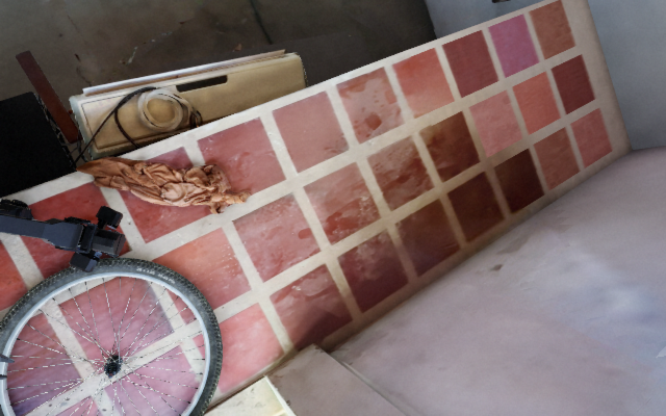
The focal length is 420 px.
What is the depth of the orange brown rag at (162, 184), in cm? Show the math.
True size ≈ 13.3 cm
Endpoints: (159, 203), (166, 163)
Size in the image = sqrt((166 - 159)^2 + (203 - 163)^2) = 41 px
Distance from the camera = focal length * true size / size in the image = 420 * 13.3 / 41 = 136.2 cm
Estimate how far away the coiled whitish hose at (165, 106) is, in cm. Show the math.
True size ≈ 15.9 cm
Endpoints: (165, 89), (165, 130)
Size in the image = 130 - 89 = 41 px
Distance from the camera = focal length * true size / size in the image = 420 * 15.9 / 41 = 162.9 cm
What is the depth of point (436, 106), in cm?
182.6
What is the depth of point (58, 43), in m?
2.249
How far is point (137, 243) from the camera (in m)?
1.352
